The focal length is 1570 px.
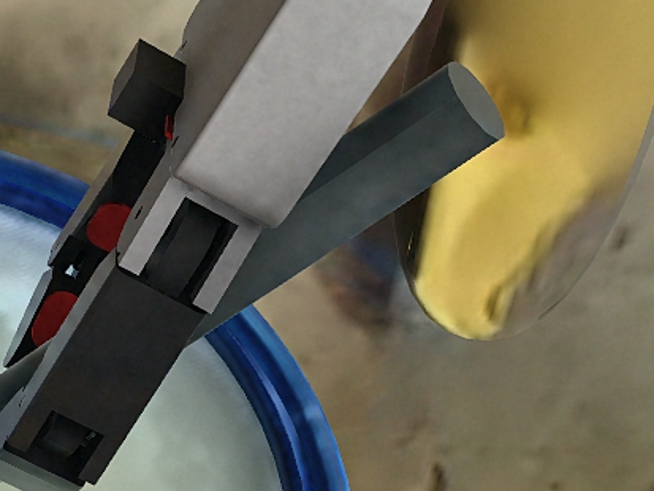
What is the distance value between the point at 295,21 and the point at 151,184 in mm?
104

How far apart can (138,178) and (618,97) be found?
0.301m

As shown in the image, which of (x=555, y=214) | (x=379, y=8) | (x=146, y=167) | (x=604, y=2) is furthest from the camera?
(x=555, y=214)

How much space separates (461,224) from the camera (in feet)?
3.089

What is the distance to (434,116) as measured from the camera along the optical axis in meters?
0.595

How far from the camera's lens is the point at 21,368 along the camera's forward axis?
69.5 centimetres

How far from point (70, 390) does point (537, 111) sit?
37.1cm

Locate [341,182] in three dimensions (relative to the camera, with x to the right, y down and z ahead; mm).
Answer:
(6, -25, 614)

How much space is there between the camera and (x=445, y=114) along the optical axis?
59.3cm

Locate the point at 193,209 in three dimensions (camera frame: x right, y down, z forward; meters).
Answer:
(-0.051, -0.014, 0.600)

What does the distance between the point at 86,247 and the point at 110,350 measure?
0.146m

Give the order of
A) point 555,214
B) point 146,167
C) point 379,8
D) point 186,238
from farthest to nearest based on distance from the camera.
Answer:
point 555,214 → point 146,167 → point 186,238 → point 379,8

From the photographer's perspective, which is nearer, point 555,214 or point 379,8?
point 379,8

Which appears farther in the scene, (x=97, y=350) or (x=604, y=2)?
(x=604, y=2)

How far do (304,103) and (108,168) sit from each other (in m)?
0.197

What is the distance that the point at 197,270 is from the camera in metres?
0.621

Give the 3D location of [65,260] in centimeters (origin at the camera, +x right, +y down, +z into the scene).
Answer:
(-12.6, 0.7, 74.9)

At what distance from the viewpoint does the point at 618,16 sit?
851 millimetres

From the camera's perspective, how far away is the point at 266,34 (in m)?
0.549

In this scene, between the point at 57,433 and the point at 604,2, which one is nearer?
the point at 57,433

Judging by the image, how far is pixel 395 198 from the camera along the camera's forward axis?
0.616 metres

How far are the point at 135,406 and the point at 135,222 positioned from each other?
74 mm

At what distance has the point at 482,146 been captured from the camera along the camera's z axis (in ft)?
1.975
